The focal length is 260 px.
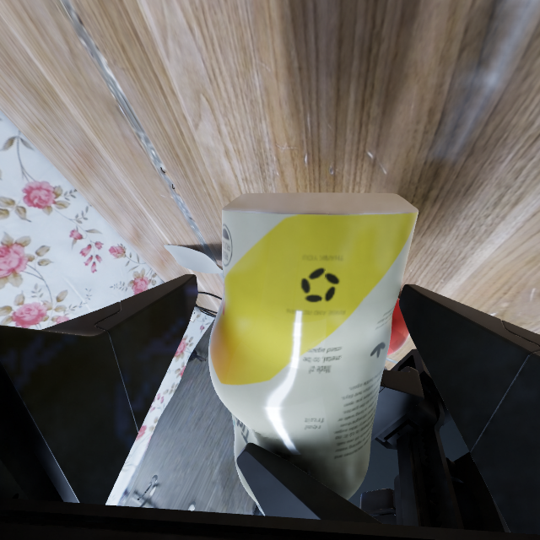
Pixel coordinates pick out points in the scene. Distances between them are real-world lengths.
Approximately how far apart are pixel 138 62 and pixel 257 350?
26.0cm

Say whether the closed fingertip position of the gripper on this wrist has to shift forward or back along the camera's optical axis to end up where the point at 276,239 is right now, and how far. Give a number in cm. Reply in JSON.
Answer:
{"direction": "back", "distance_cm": 4.4}

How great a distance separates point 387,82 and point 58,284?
2.017ft

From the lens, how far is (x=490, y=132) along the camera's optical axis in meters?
0.16

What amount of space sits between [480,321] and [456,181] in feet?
0.52

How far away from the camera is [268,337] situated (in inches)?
3.16

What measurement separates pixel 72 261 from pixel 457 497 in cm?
63.7

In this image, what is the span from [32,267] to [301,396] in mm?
574

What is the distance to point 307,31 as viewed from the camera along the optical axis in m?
0.15

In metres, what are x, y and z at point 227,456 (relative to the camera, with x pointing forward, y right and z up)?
(1.669, -0.274, -1.195)

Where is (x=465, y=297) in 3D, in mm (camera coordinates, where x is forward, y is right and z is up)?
(284, 213, -30)

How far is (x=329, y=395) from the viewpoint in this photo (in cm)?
8.7

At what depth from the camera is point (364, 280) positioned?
0.228ft

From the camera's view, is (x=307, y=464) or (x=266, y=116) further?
(x=266, y=116)

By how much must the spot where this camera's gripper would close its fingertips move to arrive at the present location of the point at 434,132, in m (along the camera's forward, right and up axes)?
(0.056, 0.095, 0.098)

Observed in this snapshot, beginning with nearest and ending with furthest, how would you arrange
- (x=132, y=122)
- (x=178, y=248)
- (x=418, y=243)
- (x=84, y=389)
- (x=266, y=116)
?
(x=84, y=389), (x=266, y=116), (x=418, y=243), (x=132, y=122), (x=178, y=248)

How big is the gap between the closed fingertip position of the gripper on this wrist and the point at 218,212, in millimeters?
266

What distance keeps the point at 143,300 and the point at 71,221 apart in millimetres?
551

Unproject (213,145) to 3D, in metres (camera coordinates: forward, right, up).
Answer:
(0.257, -0.056, 0.123)

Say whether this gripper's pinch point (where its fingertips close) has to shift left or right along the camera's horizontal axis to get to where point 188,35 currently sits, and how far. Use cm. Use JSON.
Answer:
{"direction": "left", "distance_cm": 6.9}

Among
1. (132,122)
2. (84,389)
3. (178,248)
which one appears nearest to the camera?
(84,389)

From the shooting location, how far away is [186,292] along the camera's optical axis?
0.322 ft

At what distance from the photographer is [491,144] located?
0.528 feet

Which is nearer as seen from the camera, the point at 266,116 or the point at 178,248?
the point at 266,116

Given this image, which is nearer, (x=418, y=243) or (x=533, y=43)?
(x=533, y=43)

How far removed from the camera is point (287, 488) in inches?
3.53

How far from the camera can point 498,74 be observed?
0.443 feet
